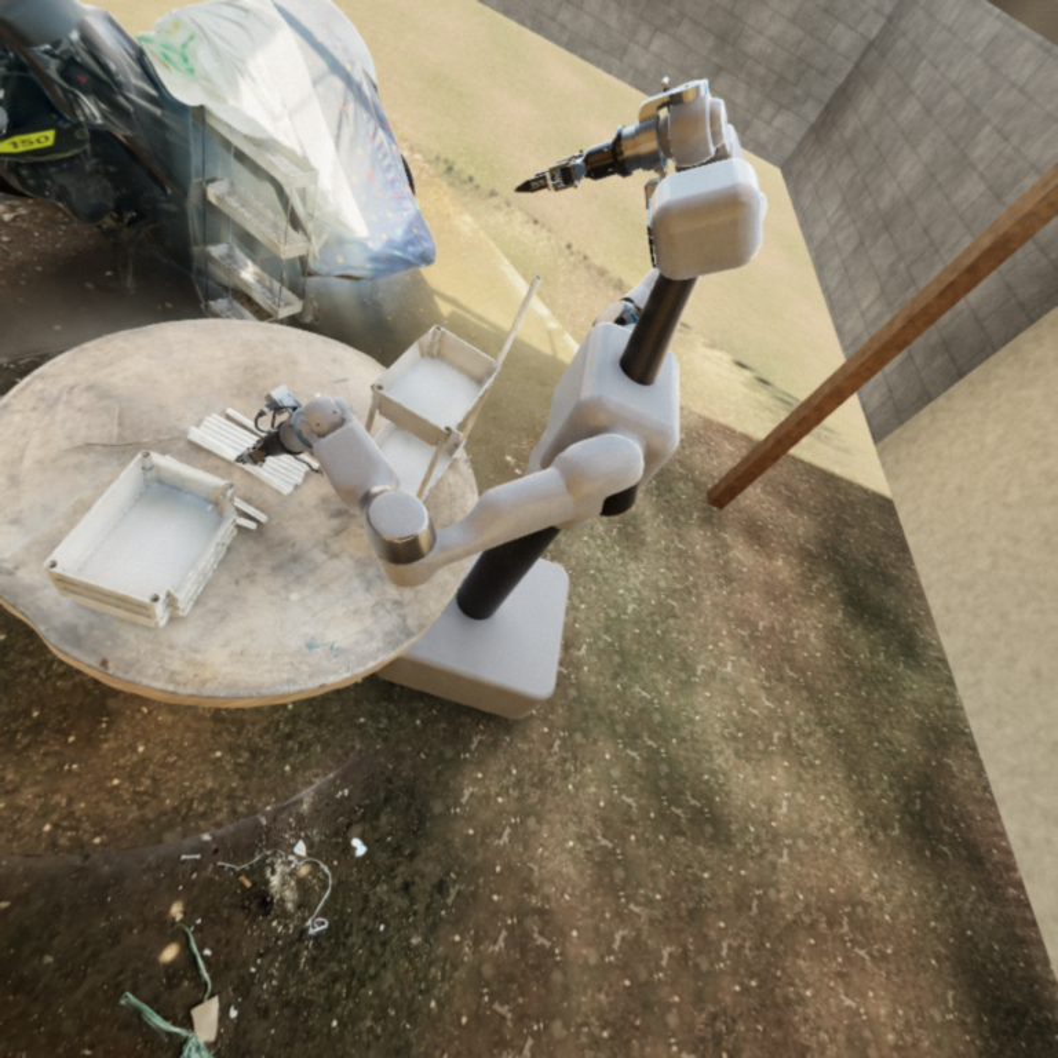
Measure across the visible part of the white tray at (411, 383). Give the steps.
True size ≈ 18.6 cm
Edges: (398, 358), (469, 411)
Size in pixels = sqrt((469 - 398)^2 + (411 - 358)^2) = 89 px
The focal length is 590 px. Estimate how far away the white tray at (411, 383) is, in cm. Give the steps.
Distance = focal length * true size / size in pixels = 590 * 18.6 / 89 = 123.3 cm
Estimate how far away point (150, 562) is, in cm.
104.5
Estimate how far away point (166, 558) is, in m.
1.059
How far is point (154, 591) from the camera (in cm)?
102.2
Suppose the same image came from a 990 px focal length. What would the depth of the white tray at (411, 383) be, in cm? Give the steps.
Distance = focal length * true size / size in pixels = 990 * 18.6 / 89 = 206.9 cm
